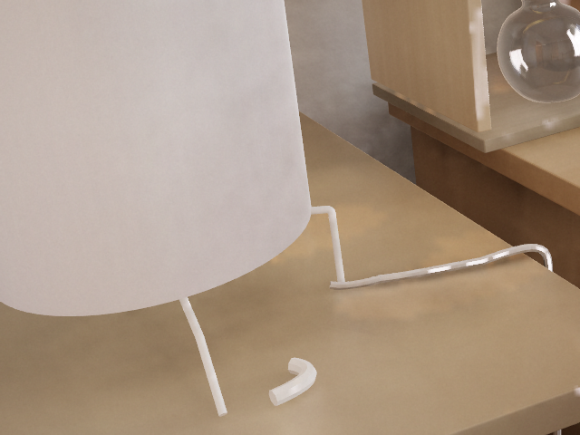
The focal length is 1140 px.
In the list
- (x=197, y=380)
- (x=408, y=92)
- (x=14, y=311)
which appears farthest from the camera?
(x=408, y=92)

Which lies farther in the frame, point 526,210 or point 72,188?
point 526,210

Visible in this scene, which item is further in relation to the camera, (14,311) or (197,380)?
(14,311)

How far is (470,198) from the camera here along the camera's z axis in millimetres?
1326

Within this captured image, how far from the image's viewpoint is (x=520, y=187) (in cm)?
120.8

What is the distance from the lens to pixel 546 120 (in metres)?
1.207

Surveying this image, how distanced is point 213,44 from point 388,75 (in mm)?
623

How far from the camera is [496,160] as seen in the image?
1.204 m

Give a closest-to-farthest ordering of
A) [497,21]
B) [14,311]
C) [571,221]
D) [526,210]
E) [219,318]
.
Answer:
[219,318] → [14,311] → [571,221] → [526,210] → [497,21]

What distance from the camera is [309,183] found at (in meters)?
1.172

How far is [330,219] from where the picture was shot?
92.2 cm

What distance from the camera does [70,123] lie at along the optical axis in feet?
2.449

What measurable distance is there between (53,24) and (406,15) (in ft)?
2.061

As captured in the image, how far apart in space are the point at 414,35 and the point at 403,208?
274 mm

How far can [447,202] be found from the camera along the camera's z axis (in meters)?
1.389

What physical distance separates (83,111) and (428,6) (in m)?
0.574

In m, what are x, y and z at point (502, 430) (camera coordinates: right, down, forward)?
(0.139, 0.140, 0.746)

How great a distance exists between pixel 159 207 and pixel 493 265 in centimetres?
30.9

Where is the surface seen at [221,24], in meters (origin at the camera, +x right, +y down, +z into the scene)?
(-0.046, -0.130, 0.768)

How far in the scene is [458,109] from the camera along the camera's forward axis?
1218 millimetres

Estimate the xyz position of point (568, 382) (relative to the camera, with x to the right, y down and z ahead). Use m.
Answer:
(0.188, 0.111, 0.765)

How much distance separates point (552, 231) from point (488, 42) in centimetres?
40.7

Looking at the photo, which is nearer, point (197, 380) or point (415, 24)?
point (197, 380)
